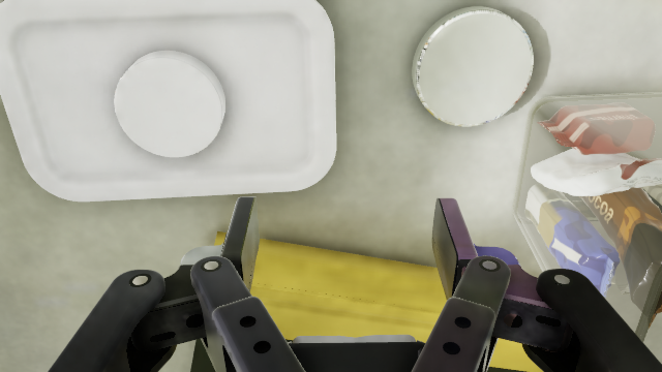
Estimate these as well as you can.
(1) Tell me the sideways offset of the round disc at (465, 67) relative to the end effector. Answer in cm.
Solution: right 6.7 centimeters
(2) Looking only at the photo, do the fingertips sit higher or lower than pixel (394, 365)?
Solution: higher
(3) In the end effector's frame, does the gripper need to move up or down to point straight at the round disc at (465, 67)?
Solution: up
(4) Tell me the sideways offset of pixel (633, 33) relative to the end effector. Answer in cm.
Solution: right 16.1 centimeters
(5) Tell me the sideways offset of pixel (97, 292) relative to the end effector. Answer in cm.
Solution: left 16.2 centimeters
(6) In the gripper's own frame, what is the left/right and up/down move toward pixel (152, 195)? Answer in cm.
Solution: left 10.2 centimeters, then down 3.6 centimeters
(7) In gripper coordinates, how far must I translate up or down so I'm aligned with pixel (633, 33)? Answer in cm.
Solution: up 3.9 centimeters
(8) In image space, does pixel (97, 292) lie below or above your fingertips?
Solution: below
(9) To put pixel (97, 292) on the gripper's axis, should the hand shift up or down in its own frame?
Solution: down
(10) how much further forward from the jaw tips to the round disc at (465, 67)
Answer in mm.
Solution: 109 millimeters
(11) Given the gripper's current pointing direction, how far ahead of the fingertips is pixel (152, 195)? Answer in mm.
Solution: 78 millimeters
